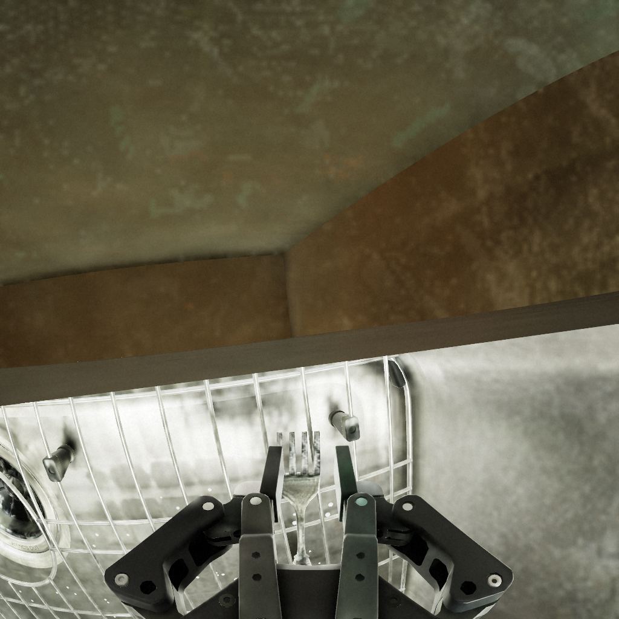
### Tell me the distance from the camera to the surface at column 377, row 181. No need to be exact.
36 centimeters

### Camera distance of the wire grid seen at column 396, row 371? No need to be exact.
20 centimeters

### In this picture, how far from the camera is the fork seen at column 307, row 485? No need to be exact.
17 centimeters

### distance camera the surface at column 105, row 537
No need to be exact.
15 centimeters

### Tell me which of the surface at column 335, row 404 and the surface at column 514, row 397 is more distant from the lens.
The surface at column 335, row 404

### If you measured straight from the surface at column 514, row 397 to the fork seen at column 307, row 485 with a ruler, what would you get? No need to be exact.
13 centimeters

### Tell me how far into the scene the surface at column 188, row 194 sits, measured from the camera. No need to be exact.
33 centimeters

